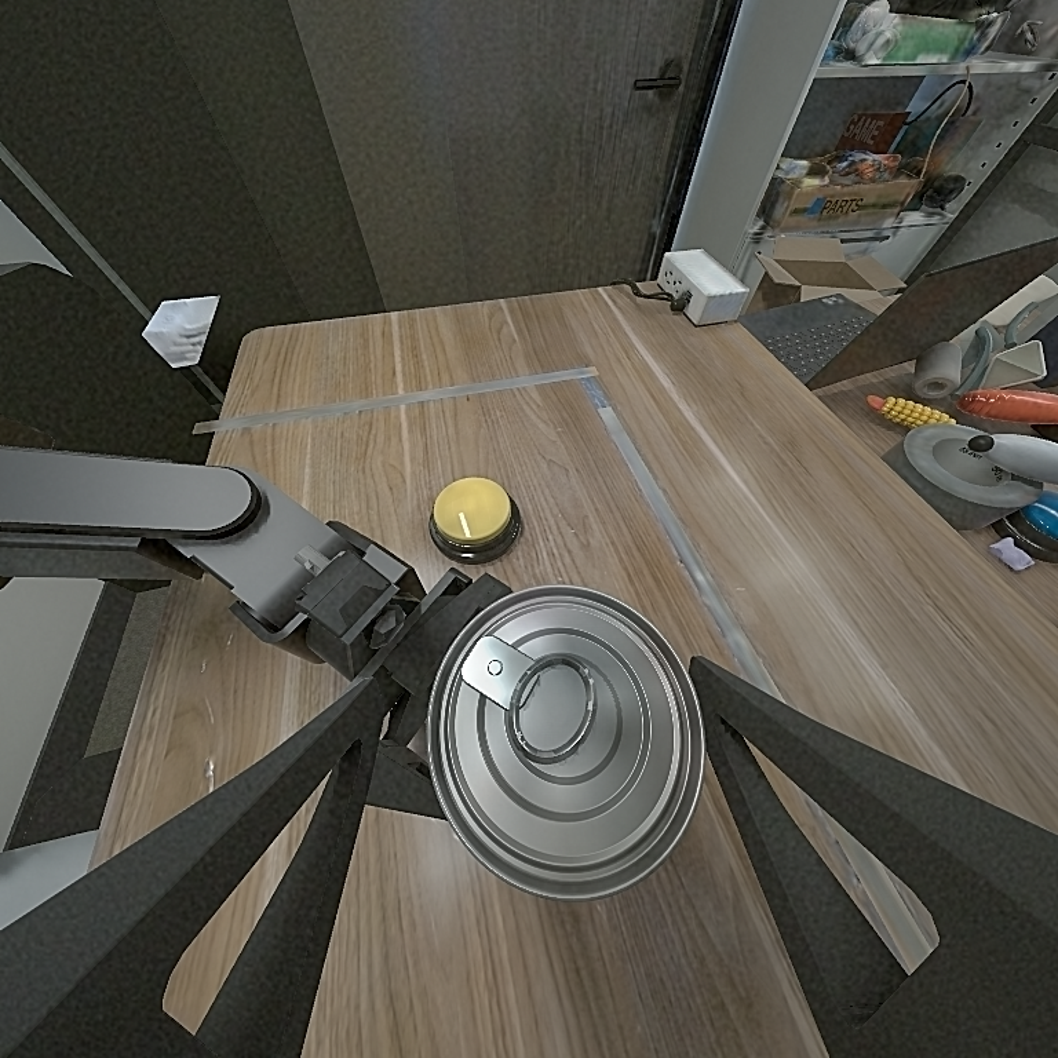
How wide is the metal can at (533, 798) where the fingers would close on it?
roughly 6.5 centimeters
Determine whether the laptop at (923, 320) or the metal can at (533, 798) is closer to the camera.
the metal can
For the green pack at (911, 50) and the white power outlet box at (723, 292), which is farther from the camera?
the green pack
